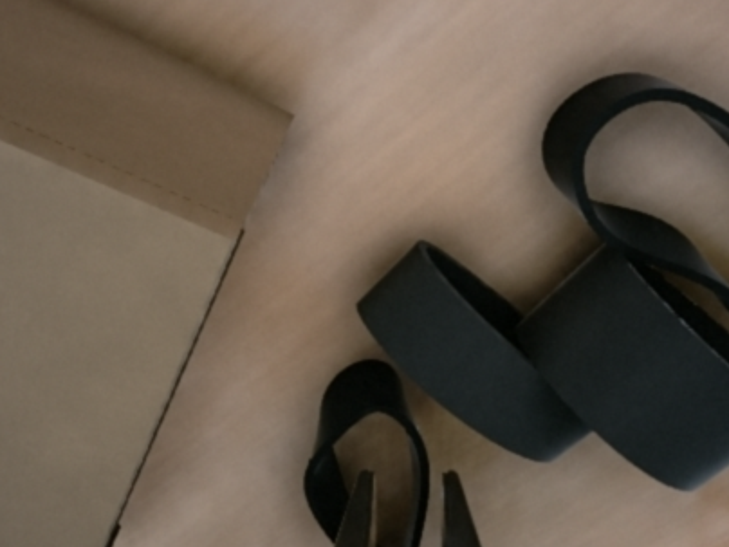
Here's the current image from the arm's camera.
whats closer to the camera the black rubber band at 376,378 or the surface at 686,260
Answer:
the surface at 686,260
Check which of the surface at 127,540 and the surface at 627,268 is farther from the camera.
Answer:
the surface at 127,540
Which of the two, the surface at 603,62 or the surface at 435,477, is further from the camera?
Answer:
the surface at 435,477
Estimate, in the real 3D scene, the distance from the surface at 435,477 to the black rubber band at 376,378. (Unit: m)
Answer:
0.033 meters
